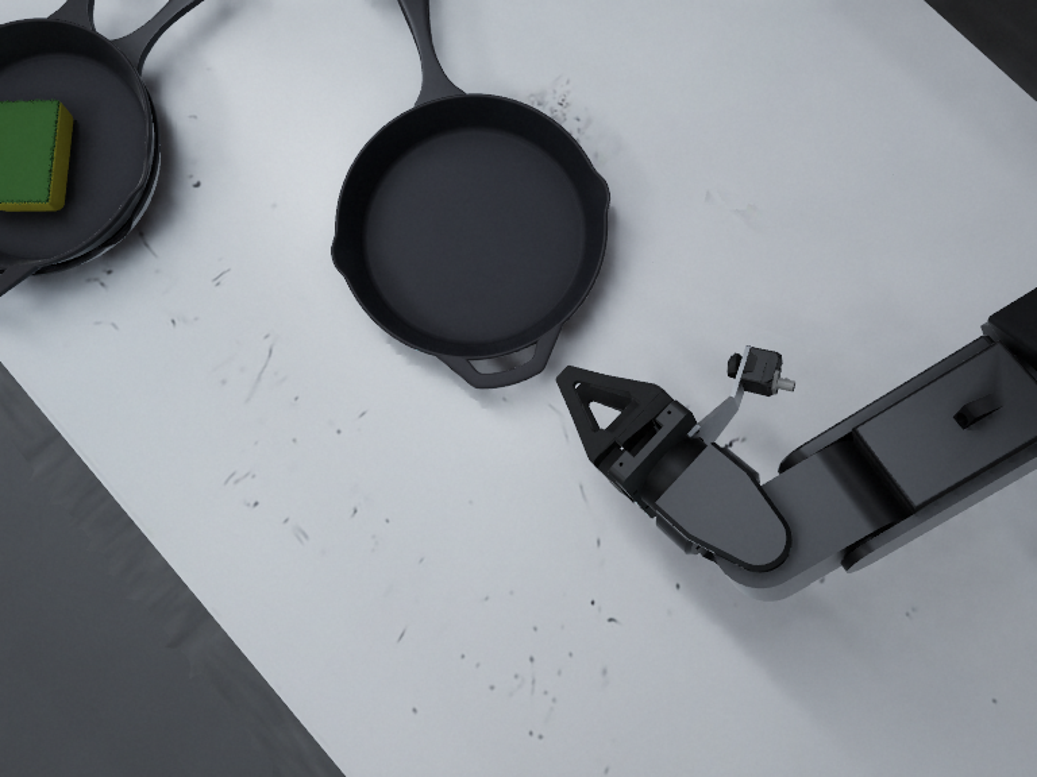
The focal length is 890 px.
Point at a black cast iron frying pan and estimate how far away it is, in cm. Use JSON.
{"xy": [470, 259], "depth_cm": 75.2}
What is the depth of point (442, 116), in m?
0.750
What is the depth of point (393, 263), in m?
0.753
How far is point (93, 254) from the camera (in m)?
0.738
